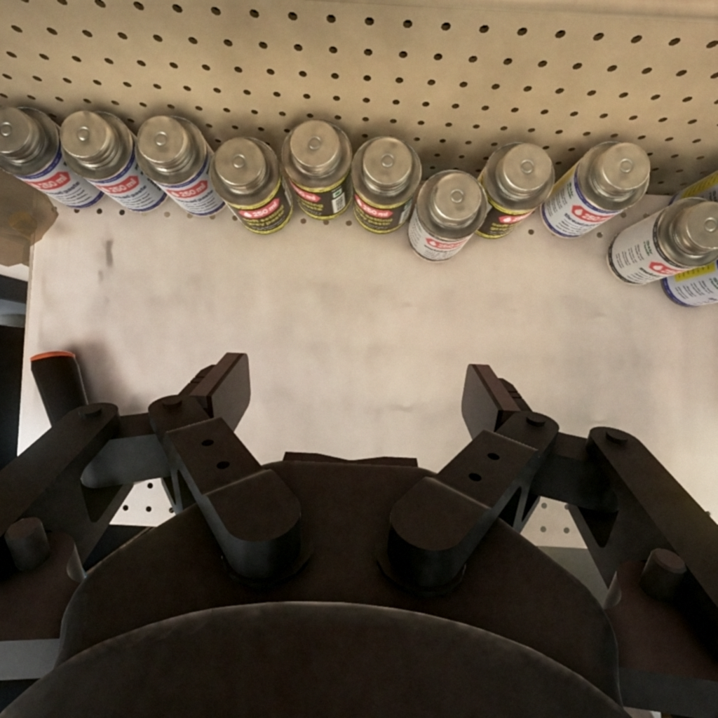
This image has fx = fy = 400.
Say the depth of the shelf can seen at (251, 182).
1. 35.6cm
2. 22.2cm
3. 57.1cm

1.

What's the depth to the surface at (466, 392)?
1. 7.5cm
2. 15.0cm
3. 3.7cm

2.

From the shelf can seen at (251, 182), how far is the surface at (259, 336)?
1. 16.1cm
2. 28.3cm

1.

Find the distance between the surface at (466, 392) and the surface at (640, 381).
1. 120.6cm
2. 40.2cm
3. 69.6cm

2.

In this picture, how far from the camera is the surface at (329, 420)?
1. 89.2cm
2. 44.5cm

2.

